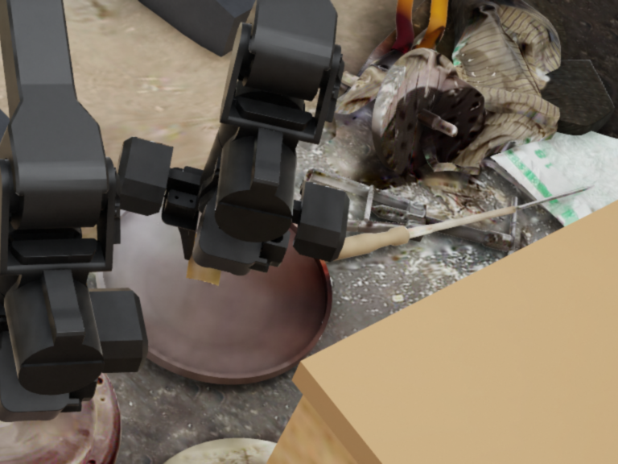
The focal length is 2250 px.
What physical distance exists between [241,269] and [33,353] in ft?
1.021

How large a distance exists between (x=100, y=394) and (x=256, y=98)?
0.835ft

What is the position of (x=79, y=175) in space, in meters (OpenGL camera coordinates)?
(-0.148, 0.037, -1.456)

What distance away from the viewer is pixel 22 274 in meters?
1.471

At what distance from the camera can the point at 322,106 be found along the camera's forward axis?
166.1 cm

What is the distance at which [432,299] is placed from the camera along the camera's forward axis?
1214mm

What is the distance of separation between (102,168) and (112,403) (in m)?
0.307

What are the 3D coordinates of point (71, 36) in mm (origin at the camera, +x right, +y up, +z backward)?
(-229, 188, -2171)

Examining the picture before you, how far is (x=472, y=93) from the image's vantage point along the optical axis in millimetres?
2058

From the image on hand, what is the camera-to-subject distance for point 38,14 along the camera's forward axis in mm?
1505

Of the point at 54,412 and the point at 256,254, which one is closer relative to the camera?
the point at 54,412

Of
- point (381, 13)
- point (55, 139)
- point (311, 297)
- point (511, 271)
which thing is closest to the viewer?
point (511, 271)

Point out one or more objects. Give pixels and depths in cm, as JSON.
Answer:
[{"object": "rotor", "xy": [401, 141], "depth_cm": 202.7}, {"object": "screwdriver", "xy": [402, 234], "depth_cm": 197.6}, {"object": "steel gear puller", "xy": [409, 208], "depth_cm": 201.0}]

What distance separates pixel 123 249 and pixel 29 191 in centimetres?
45.4

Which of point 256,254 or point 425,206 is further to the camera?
point 425,206

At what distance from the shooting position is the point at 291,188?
1.658 meters

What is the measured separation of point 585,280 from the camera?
125.1 centimetres

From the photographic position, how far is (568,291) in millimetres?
1243
